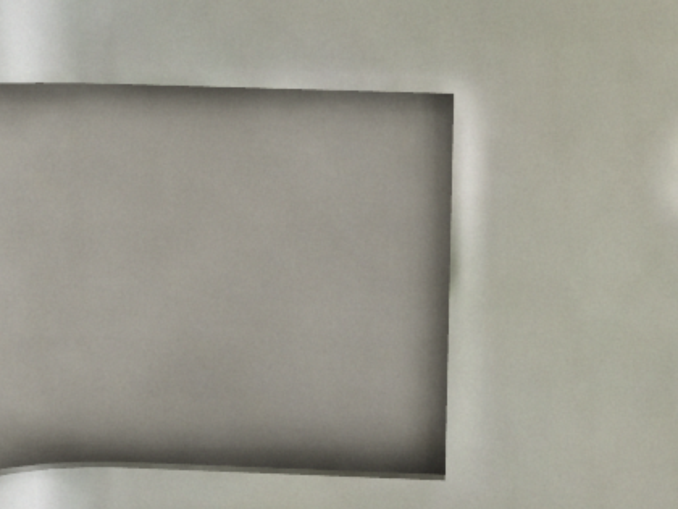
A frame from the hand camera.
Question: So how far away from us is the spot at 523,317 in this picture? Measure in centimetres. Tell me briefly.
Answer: The distance between the lens and the spot at 523,317 is 9.4 cm.

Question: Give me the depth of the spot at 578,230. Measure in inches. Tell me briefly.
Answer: From the lens, the spot at 578,230 is about 3.7 in away.

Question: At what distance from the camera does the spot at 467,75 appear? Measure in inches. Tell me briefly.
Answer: Seen from the camera, the spot at 467,75 lies at a depth of 3.6 in.

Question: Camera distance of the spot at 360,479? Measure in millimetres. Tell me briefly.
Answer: The distance between the lens and the spot at 360,479 is 96 mm.

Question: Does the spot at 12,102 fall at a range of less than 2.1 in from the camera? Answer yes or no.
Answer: No.

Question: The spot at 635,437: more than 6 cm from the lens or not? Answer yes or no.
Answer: Yes.

